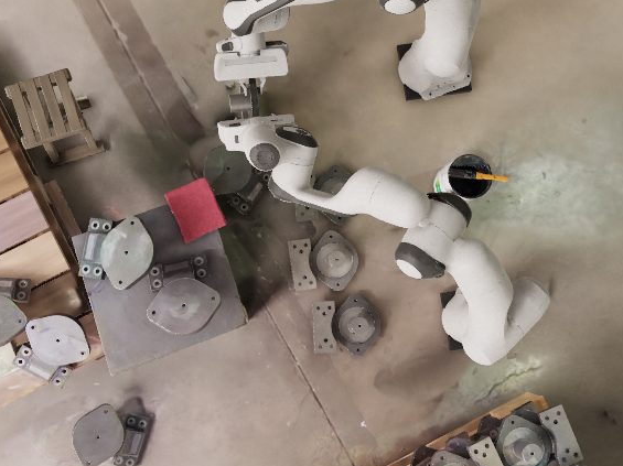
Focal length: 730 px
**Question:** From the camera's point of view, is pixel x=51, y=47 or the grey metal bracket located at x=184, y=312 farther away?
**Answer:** pixel x=51, y=47

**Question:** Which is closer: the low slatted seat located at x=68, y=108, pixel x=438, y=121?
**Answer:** low slatted seat located at x=68, y=108

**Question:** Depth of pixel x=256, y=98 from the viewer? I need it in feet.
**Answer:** 6.4

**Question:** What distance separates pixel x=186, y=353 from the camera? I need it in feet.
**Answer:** 6.8

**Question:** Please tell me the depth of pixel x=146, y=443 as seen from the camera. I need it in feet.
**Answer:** 6.7

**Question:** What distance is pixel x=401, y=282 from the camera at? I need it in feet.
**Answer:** 7.1

